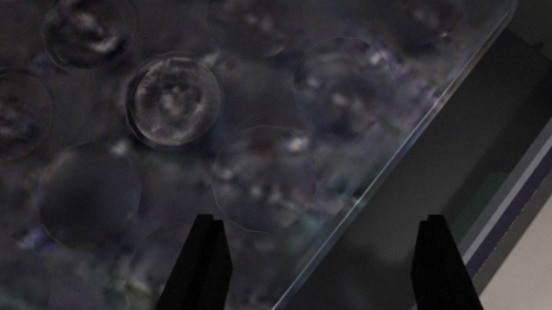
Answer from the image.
How far is the grey round cap displaced sideways from the gripper fingers (cm)? Tell me briefly.
That's 7.1 cm to the left.
How far are the fingers' ends from the dark round disc at column 15, row 131 (cm)? Tell me briefly.
The fingertips are 17.2 cm from the dark round disc at column 15, row 131.
Along the gripper's pointing direction, how far is the fingertip plane from the grey round cap (cm)? Tell me briefly.
The grey round cap is 8.3 cm ahead.
If we only count the gripper's forward direction, how far is the point at column 266, row 264 from the fingertips (cm)? Tell me briefly.
3.6 cm ahead.
